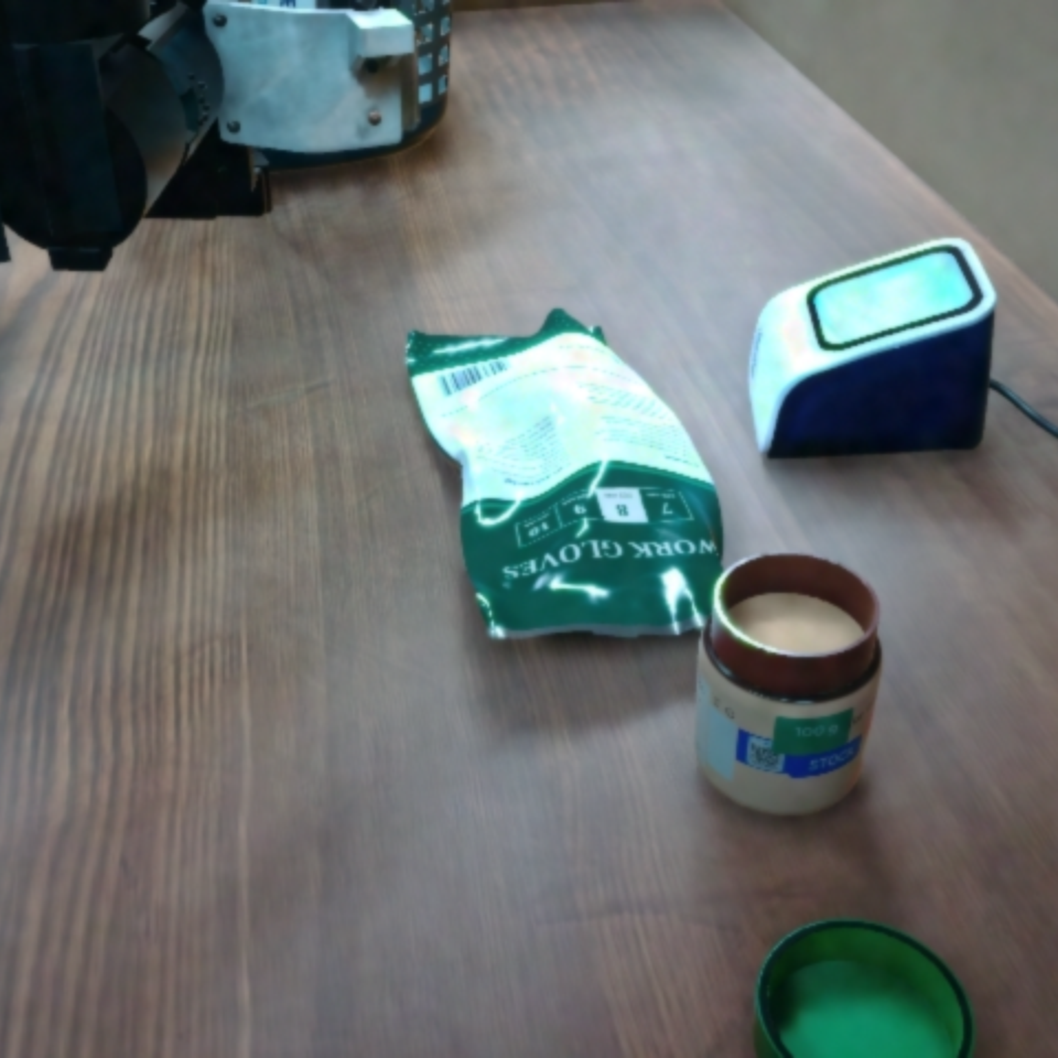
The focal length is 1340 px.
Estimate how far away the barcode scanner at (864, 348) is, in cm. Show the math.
Physical size: about 12.4 cm
Edges: (752, 355), (991, 342)
Apparent size = sqrt((991 - 752)^2 + (355 - 342)^2) = 239 px
Distance from the camera = focal length * physical size / apparent size = 1340 * 12.4 / 239 = 69.5 cm
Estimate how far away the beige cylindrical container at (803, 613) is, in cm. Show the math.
Physical size: about 10.0 cm
Edges: (781, 815), (795, 551)
Apparent size = sqrt((795 - 781)^2 + (815 - 551)^2) = 264 px
Distance from the camera = focal length * physical size / apparent size = 1340 * 10.0 / 264 = 50.8 cm
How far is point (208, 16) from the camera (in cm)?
48.6
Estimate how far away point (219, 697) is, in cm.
57.8
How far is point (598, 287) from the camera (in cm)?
86.7
